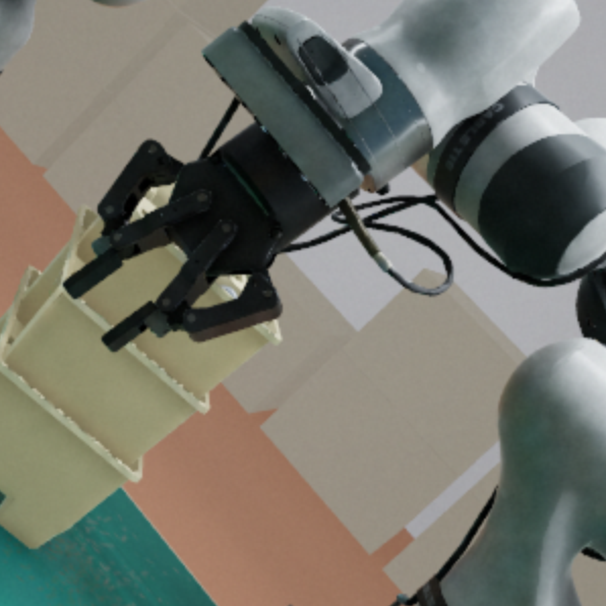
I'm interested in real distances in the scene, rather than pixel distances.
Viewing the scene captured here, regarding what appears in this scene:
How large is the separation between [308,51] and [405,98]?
0.067 metres

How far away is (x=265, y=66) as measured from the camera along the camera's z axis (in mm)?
690

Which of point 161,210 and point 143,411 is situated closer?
point 161,210

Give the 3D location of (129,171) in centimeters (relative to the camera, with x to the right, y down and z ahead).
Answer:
(-10.9, -8.2, 76.3)

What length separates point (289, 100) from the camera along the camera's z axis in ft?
2.239

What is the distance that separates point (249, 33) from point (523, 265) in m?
0.238

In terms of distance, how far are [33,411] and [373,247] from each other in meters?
0.292

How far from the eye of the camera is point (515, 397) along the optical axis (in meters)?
0.867

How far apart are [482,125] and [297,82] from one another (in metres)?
0.167

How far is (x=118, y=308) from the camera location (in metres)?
0.862

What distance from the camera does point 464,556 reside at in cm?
90.4

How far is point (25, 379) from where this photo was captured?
2.870 feet

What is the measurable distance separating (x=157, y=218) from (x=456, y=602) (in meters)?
0.344

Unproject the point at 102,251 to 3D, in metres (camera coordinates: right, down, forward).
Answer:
(-0.123, -0.032, 0.754)

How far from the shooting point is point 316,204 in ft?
2.449

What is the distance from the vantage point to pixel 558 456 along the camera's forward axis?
33.21 inches

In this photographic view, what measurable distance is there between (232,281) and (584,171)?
31.6cm

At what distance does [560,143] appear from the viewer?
782mm

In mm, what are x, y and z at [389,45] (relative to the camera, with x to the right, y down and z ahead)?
(52, -156, 743)

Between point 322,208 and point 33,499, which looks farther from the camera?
point 33,499

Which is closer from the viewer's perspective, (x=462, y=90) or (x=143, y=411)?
(x=462, y=90)
